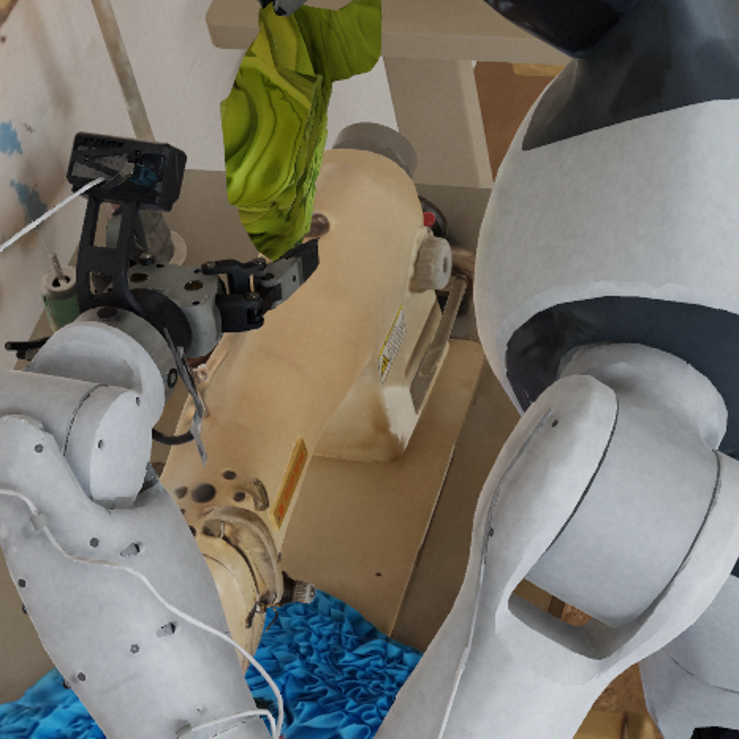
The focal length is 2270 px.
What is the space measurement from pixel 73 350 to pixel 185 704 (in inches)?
9.12

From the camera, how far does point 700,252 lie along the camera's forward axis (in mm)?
1229

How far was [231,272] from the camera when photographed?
4.694 feet

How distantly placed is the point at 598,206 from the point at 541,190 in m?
0.058

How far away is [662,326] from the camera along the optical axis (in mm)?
1245

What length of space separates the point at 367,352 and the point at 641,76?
0.574 m

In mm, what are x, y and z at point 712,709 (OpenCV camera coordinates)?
(234, 232, 1567)

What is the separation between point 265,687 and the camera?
1.748 meters

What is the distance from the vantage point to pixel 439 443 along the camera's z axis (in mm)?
1926

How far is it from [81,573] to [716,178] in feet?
1.341

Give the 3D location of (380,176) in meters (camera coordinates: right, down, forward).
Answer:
(0.009, -0.156, 1.835)

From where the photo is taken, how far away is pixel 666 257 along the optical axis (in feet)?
4.046

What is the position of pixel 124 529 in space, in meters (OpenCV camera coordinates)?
(-0.136, 0.089, 1.262)

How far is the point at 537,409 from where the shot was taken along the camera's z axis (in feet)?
4.045

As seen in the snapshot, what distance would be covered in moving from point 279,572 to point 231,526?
4.9 cm

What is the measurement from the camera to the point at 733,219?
48.40 inches

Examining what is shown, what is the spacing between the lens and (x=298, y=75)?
1.560 meters

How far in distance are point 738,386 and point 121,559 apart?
0.353 meters
